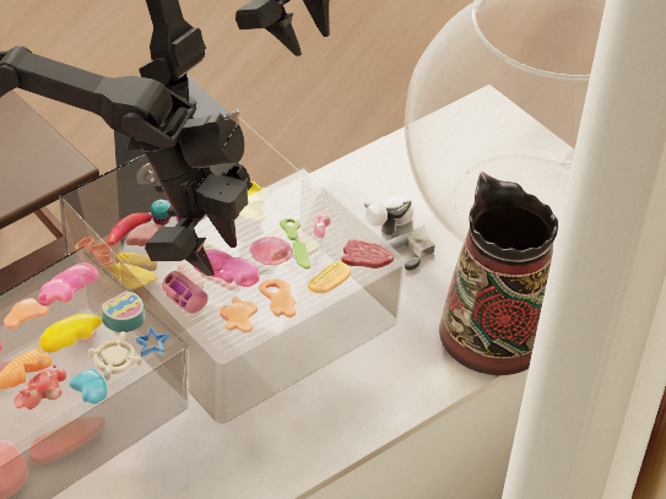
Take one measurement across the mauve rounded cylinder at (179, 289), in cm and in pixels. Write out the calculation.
Actual size: about 6.6 cm
Edge pixels: (165, 278), (203, 308)
Size in pixels = sqrt((203 - 165)^2 + (308 - 278)^2) = 48 px
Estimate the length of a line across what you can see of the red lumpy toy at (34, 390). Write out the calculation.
Actual size: about 7.2 cm
Edge pixels: (13, 399), (65, 377)
Size in pixels = sqrt((65 - 13)^2 + (399 - 377)^2) = 56 px
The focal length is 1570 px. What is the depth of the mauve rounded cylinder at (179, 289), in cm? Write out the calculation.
Depth = focal length * actual size / size in pixels = 1570 * 6.6 / 48 = 215.9 cm
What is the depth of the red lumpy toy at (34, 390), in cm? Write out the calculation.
Depth = focal length * actual size / size in pixels = 1570 * 7.2 / 56 = 201.9 cm
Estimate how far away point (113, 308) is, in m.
2.07
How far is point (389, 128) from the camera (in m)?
3.53
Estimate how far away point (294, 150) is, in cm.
348.4
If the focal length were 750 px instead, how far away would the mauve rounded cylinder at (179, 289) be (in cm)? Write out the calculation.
Depth = focal length * actual size / size in pixels = 750 * 6.6 / 48 = 103.1 cm
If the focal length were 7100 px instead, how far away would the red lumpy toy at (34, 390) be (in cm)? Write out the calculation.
Depth = focal length * actual size / size in pixels = 7100 * 7.2 / 56 = 912.9 cm
